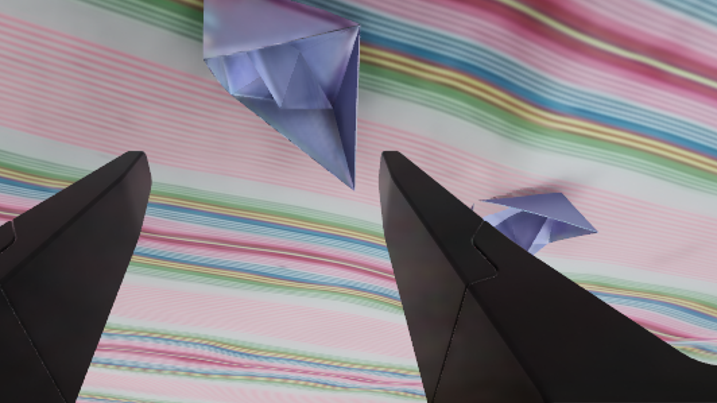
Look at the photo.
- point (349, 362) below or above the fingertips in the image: Below.
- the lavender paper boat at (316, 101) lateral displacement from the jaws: Right 1.3cm.
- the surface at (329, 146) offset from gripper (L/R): Right 1.7cm.
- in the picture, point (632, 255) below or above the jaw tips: Below.
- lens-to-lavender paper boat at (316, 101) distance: 17.4cm.
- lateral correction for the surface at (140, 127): Left.
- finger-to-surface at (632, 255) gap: 24.5cm.
